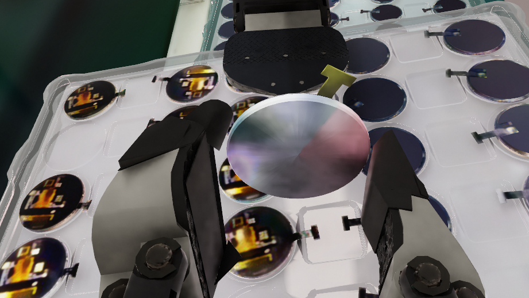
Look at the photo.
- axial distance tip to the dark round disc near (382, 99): 0.14 m.
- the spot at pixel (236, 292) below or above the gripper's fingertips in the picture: Below.
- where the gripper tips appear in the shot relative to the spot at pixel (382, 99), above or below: Below.
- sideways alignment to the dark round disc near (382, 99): Right 0.07 m.
